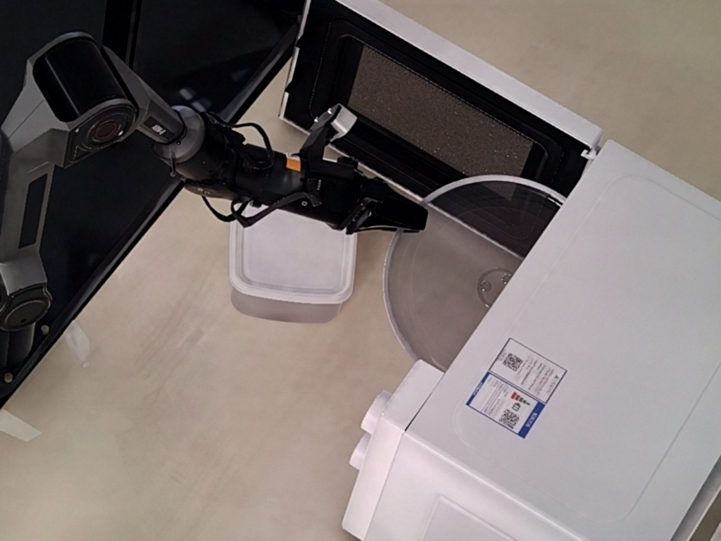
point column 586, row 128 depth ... 2.4 metres
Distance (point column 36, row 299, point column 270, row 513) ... 0.3 metres
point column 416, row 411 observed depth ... 2.2 metres
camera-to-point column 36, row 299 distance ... 2.3 metres
